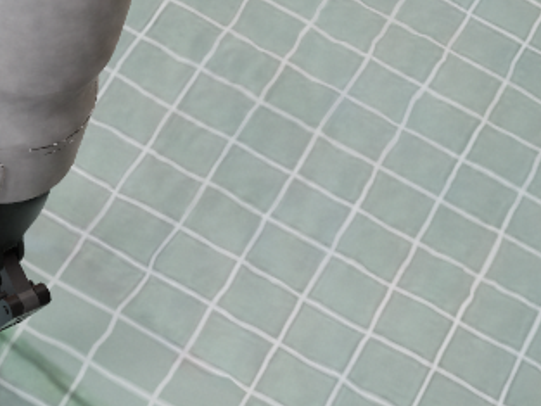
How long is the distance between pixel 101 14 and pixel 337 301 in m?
0.41

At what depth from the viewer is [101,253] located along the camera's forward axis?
957 mm

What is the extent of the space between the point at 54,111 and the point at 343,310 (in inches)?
14.32

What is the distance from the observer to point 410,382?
0.95 metres

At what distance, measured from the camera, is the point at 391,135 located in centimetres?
104.3

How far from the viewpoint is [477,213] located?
1026 mm

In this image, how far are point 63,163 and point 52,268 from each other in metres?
0.26

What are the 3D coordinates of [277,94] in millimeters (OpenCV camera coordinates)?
(5, -77, 1041)

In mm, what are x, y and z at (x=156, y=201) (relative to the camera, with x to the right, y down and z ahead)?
(-77, -1, 984)

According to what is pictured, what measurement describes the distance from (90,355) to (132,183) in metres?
0.13

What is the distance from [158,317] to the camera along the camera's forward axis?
94.2 cm

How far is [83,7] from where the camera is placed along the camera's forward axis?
596mm

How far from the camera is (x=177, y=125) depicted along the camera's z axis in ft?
3.33

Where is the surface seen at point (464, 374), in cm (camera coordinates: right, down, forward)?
(12.7, 11.2, 96.4)

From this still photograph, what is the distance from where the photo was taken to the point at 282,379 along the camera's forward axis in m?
0.94

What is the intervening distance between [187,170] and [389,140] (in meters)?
0.15

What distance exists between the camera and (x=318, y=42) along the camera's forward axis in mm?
1071
